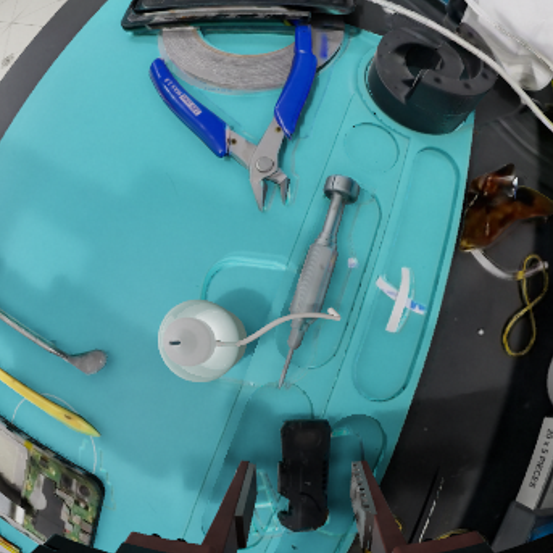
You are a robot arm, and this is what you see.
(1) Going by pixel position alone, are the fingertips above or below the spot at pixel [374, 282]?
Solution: below
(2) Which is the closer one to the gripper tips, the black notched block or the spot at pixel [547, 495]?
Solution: black notched block
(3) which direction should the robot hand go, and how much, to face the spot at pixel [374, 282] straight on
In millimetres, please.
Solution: 37 to the right / 90 up
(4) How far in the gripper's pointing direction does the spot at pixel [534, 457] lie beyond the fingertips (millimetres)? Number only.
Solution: 34
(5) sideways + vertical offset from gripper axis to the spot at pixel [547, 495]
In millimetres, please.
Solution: 151 to the right / 51 down
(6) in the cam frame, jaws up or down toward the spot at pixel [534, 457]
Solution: down
